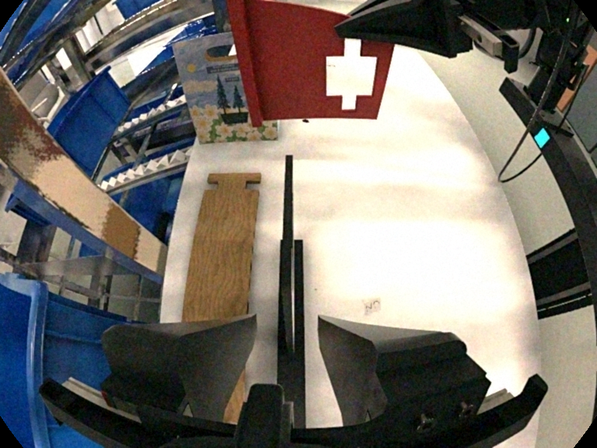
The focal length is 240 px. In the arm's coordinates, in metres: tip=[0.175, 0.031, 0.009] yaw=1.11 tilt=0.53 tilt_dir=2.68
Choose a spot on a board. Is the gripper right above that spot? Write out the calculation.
Board: at (228, 250)
Going straight down, the gripper lands at: (287, 320)
Gap right in the picture ≈ -0.068 m
Gap up in the picture ≈ 0.076 m
Picture right, in the arm's axes = (cos(yaw), sin(yaw)) = (cos(1.11), sin(1.11)) = (0.445, 0.896)
Picture up, in the arm's axes = (-sin(yaw), cos(yaw)) = (-0.896, 0.445)
Move = gap right × picture right + gap up × picture up = -0.068 × (0.445, 0.896) + 0.076 × (-0.896, 0.445) = (-0.098, -0.027) m
Goal = tip + move = (0.175, 0.031) + (-0.098, -0.027) = (0.077, 0.004) m
Length of the move = √((-0.098)² + (-0.027)²) = 0.102 m
Lined up (within 0.02 m)? 0.102 ≥ 0.02, so no
